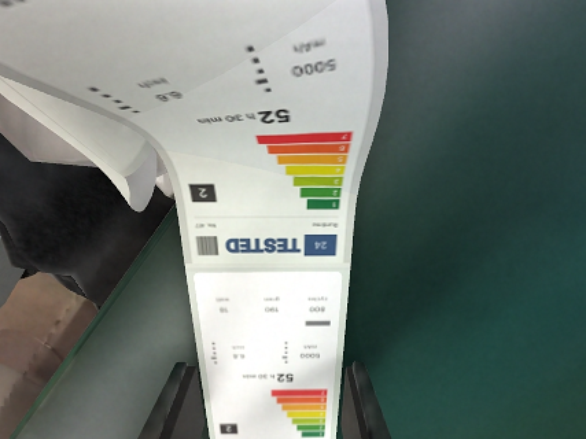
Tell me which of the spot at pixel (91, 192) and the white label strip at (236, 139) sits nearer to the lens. The white label strip at (236, 139)
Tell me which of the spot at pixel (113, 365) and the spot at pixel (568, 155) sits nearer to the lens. The spot at pixel (568, 155)
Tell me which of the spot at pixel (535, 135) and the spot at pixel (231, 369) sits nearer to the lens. The spot at pixel (535, 135)
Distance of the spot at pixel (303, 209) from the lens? 8.7 centimetres
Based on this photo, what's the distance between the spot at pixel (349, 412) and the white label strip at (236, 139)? 8.9 centimetres
